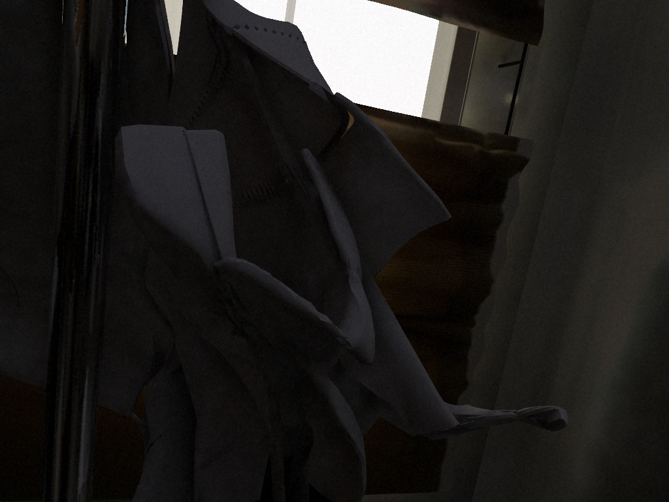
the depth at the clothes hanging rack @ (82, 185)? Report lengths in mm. Approx. 188 millimeters
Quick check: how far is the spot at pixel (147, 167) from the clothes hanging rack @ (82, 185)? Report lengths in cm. Approx. 12.9 centimeters
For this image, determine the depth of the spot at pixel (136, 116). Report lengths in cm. Approx. 21.8 centimeters
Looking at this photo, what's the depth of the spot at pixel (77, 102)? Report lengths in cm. Approx. 18.1 centimeters
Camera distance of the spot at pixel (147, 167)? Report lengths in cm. Approx. 7.6 centimeters
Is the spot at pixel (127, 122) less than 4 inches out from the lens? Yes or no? No
